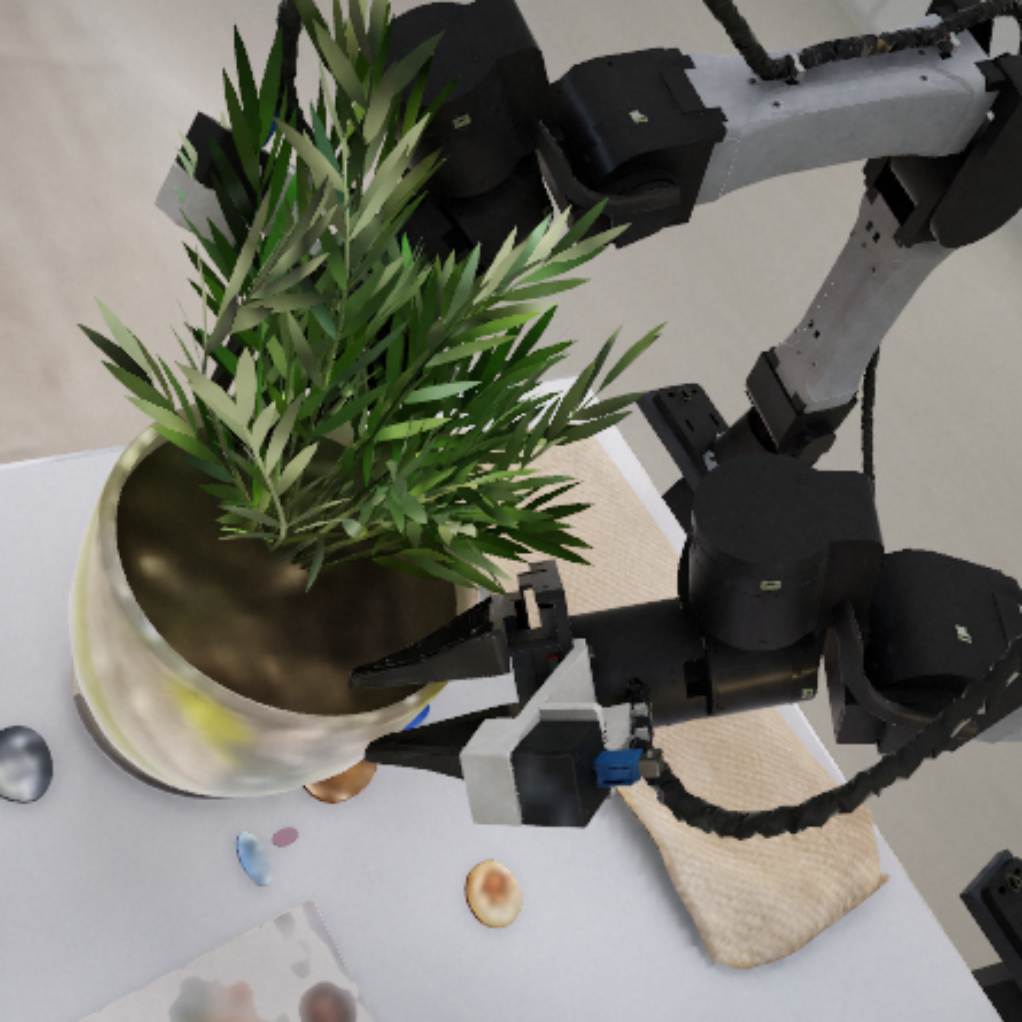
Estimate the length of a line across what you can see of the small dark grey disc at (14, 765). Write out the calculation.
Real size ≈ 3.8 cm
Opposite edges: (14, 726), (14, 800)
Apparent size = 800 − 726 = 74 px
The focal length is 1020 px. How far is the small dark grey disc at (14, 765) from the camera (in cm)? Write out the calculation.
Depth = focal length × real size / apparent size = 1020 × 3.8 / 74 = 52.4 cm
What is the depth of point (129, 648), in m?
0.418
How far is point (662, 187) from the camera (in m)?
0.496
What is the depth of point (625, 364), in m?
0.411
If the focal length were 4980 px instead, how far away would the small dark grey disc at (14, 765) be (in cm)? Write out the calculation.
Depth = focal length × real size / apparent size = 4980 × 3.8 / 74 = 255.7 cm
